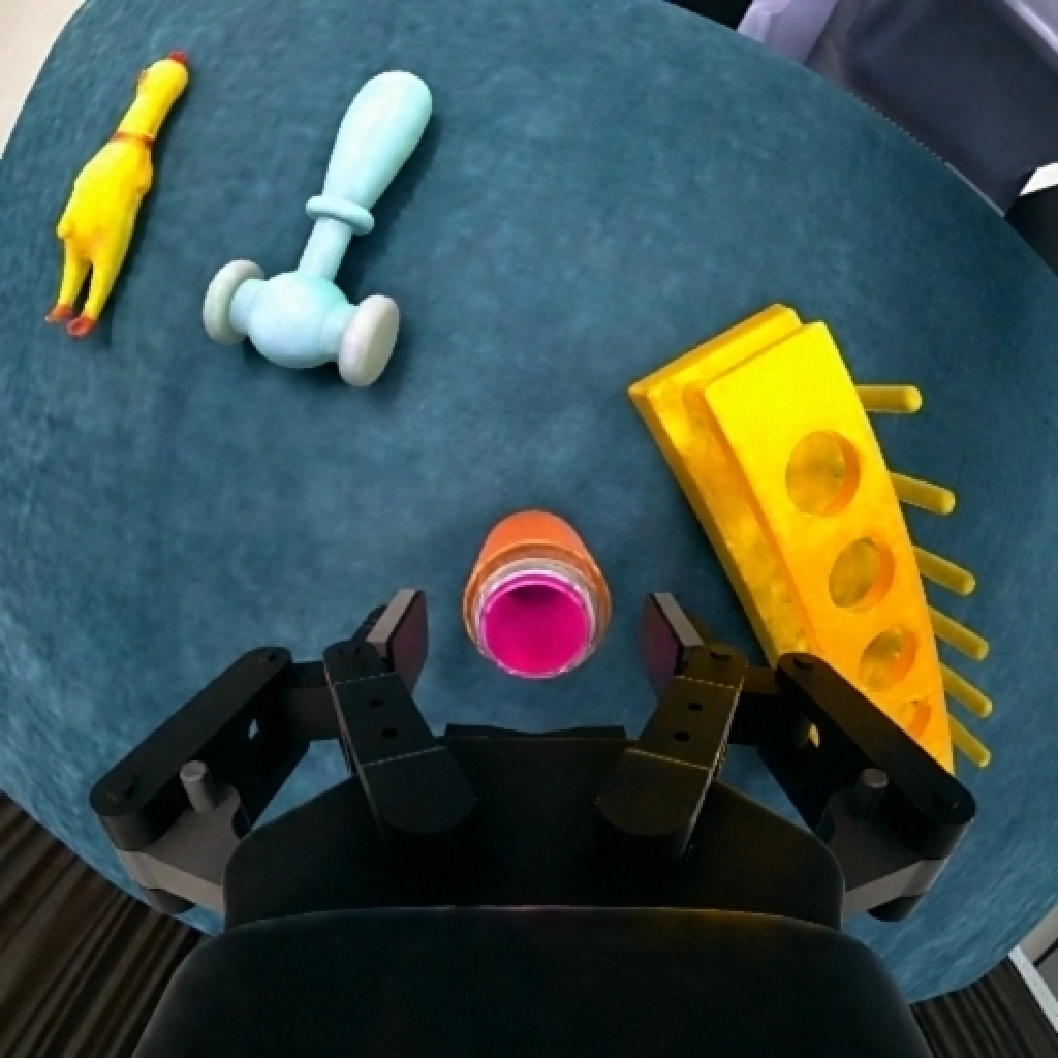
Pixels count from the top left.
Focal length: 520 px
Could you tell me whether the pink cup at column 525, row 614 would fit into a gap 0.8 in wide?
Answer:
nope
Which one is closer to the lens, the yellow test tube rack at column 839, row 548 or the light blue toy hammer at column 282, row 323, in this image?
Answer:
the yellow test tube rack
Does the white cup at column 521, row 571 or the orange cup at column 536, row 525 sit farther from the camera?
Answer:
the orange cup
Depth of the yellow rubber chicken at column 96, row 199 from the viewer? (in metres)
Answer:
~0.146 m
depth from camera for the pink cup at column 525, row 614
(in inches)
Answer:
~7.6 in
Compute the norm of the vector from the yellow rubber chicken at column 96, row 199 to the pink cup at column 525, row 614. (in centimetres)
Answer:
~27.1 cm
